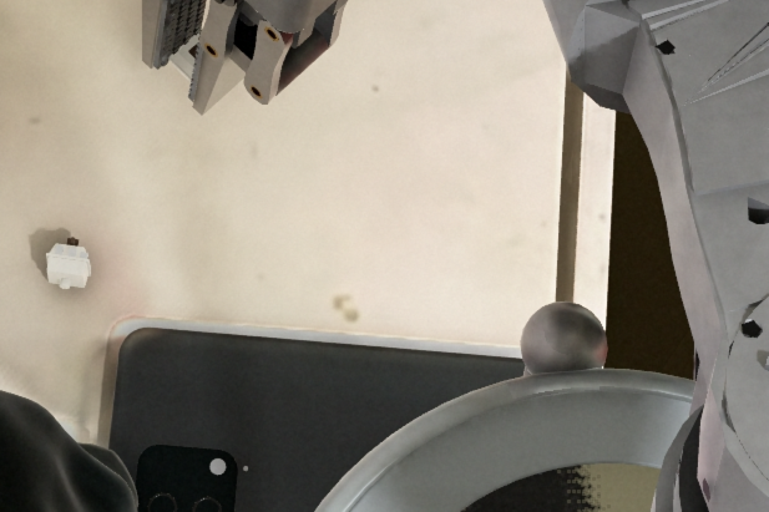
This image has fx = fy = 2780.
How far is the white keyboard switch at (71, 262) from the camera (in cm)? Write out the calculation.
Physical size ~ 1.5 cm
Edges: (47, 264), (89, 261)
Size in pixels = sqrt((89 - 47)**2 + (264 - 261)**2) = 42 px
Depth = focal length * physical size / size in pixels = 2780 * 1.5 / 42 = 99.3 cm
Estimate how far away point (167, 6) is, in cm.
91.7
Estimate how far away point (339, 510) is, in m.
0.673
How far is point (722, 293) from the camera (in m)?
0.493
